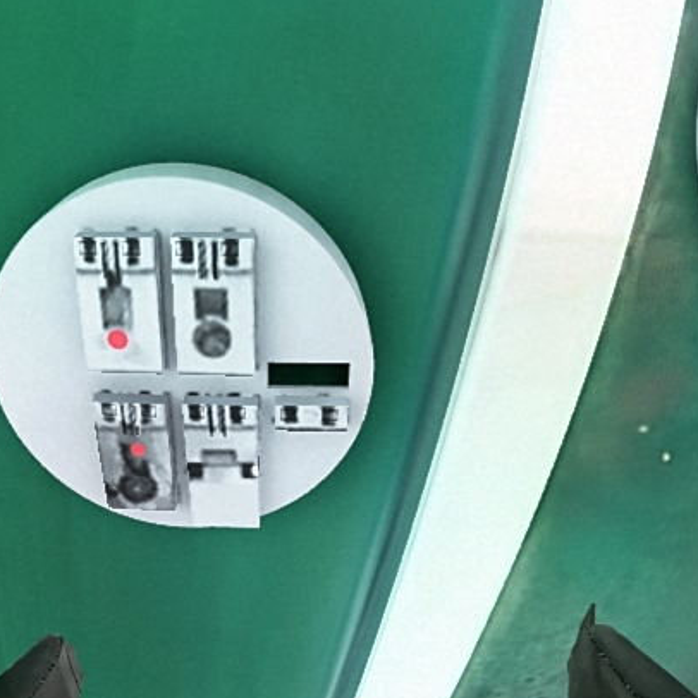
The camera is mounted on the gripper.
Measured from the fingertips in the gripper frame, the white round disc at (205,301) lies 29 mm to the left, 24 mm up and 87 mm forward.
Getting the fingertips onto the point at (279,33) requires moving 11 mm to the left, 86 mm up and 108 mm forward.
